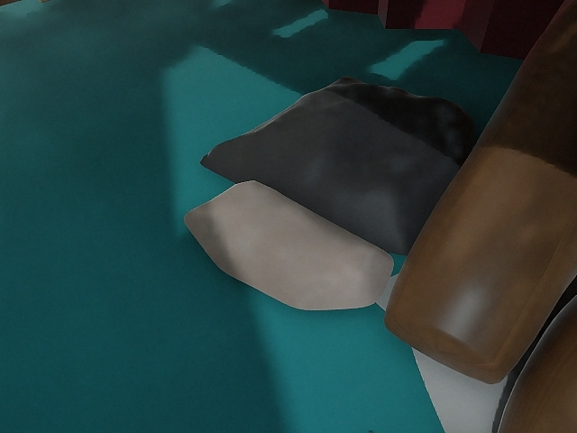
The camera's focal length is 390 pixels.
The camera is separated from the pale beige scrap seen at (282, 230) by 17 cm.
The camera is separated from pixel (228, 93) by 29 cm.
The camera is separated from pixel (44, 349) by 16 cm.
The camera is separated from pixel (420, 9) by 30 cm.
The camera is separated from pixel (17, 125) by 28 cm.
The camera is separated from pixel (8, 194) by 23 cm.
